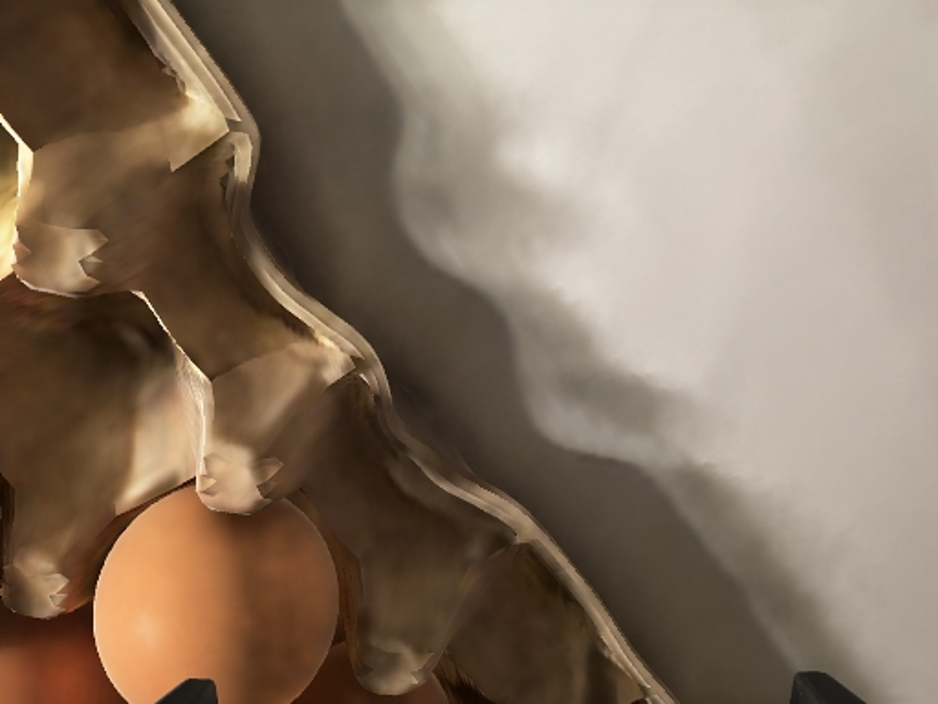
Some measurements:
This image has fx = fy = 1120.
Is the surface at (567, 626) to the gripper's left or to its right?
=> Right
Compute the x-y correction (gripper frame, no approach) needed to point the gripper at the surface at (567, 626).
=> Right: 15 mm / down: 76 mm
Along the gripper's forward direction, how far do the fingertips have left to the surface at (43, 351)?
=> 113 mm
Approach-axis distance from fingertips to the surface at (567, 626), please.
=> 112 mm
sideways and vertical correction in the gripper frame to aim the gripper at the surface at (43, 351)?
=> Left: 92 mm / down: 11 mm
